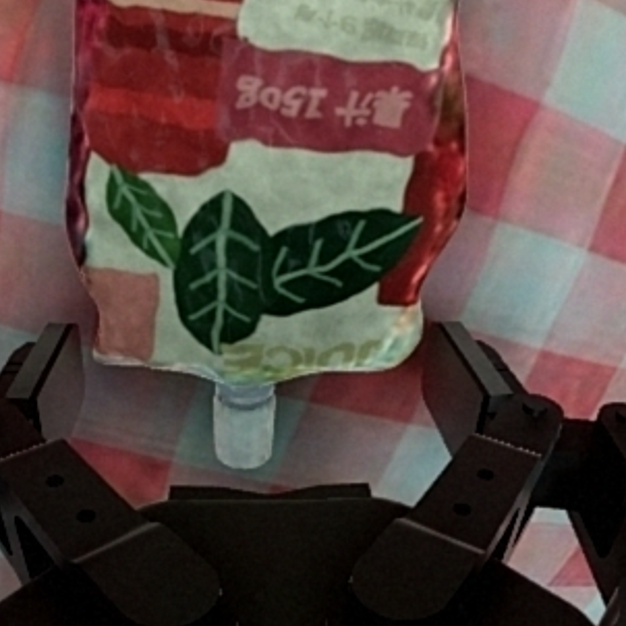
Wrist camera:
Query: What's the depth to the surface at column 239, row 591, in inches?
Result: The surface at column 239, row 591 sits about 3.0in away.
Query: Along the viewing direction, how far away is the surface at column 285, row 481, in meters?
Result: It's roughly 0.184m from the lens.
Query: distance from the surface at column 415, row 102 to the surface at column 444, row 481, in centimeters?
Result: Estimated: 7.3cm.
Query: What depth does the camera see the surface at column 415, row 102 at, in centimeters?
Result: Its depth is about 12.0cm.
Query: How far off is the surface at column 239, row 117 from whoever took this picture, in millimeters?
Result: It's roughly 115mm from the lens.
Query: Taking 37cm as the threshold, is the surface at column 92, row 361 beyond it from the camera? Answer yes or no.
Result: No
